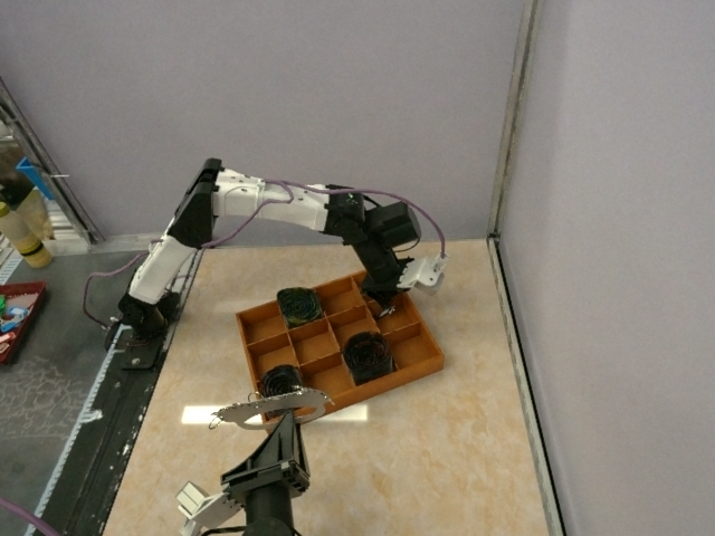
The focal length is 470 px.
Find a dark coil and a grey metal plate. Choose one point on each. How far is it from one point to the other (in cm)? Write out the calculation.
Dark coil: at (375, 352), depth ≈ 87.9 cm
Grey metal plate: at (230, 415), depth ≈ 62.2 cm
Offset across the image ≈ 20.4 cm
Depth offset = 87.9 − 62.2 = 25.7 cm
Total distance = √(offset across the image² + depth offset²) = √(20.4² + 25.7²) = 32.8 cm
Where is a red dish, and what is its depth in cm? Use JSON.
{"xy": [34, 300], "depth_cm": 112.7}
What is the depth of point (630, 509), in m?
0.550
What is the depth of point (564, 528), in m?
0.779
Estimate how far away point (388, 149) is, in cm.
104.8
